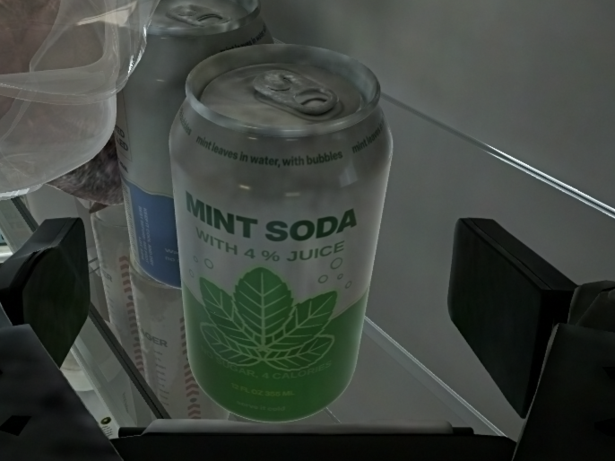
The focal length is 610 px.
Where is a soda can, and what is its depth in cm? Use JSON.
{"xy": [304, 221], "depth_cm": 15.9}
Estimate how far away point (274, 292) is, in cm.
17.4
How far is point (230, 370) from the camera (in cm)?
20.1
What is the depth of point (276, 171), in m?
0.153
